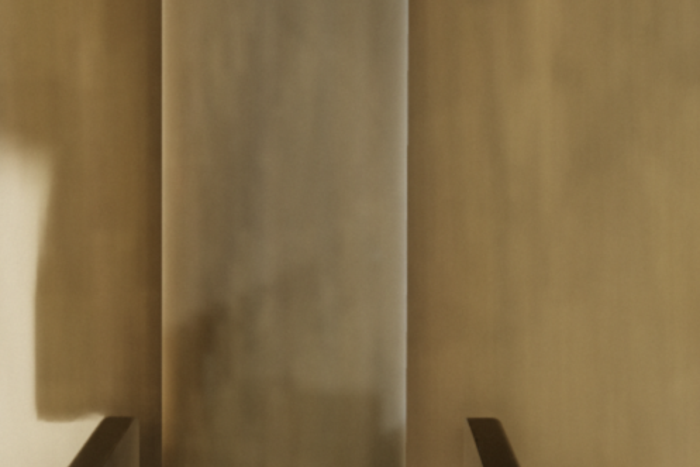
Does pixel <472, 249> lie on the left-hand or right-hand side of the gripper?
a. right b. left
a. right
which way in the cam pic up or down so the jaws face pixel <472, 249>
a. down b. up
b. up
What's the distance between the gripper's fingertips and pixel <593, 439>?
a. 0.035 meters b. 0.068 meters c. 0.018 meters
b. 0.068 meters
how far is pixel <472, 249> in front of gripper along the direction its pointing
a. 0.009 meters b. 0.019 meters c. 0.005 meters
b. 0.019 meters
